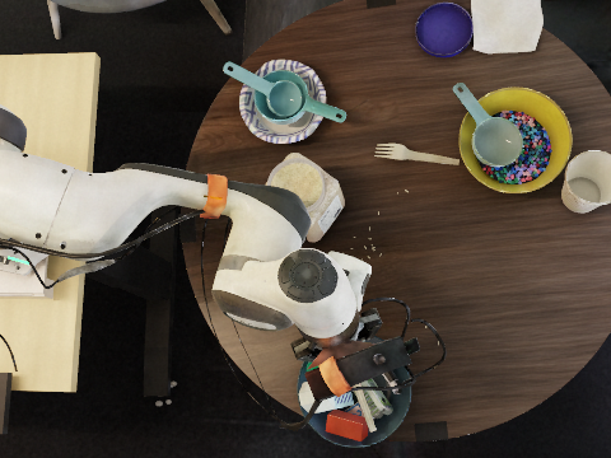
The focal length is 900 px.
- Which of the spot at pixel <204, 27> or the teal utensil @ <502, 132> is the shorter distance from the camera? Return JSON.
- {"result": "teal utensil @ <502, 132>"}
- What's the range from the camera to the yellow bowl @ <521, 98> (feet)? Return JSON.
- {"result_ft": 5}
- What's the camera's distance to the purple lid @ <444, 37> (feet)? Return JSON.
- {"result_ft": 5}
